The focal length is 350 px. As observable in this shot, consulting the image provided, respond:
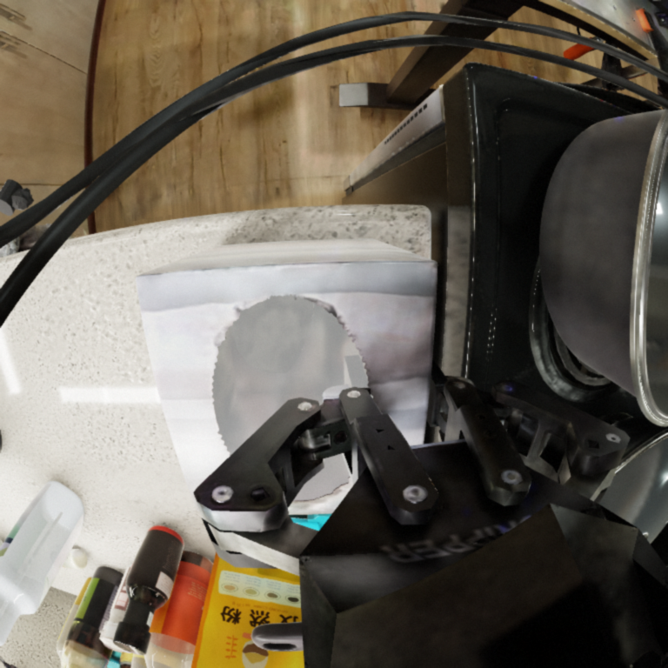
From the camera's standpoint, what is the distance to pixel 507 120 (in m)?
0.168

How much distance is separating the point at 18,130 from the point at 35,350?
2.504ft

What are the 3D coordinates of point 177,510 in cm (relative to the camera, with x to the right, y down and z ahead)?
(-17.0, 19.1, 31.5)

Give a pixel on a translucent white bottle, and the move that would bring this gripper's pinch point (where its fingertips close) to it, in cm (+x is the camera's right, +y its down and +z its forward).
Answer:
(41,523), offset (-34.1, 18.5, 6.4)

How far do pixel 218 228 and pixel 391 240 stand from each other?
4.90 inches

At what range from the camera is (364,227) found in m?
0.236

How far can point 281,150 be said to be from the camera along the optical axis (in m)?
0.954

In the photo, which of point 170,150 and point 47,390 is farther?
point 170,150

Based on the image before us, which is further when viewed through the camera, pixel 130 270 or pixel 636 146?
pixel 130 270

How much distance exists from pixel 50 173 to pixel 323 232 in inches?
38.17

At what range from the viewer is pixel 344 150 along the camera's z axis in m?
0.967

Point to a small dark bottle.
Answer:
(141, 579)

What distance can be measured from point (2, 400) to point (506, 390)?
1.545 feet

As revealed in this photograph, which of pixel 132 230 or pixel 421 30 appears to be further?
pixel 421 30

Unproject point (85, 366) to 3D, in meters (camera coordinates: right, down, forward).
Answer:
(-0.224, 0.029, 0.255)

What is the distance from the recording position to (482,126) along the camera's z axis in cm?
16.2

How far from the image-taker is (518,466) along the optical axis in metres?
0.075

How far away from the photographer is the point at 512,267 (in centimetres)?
20.1

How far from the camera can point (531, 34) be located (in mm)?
814
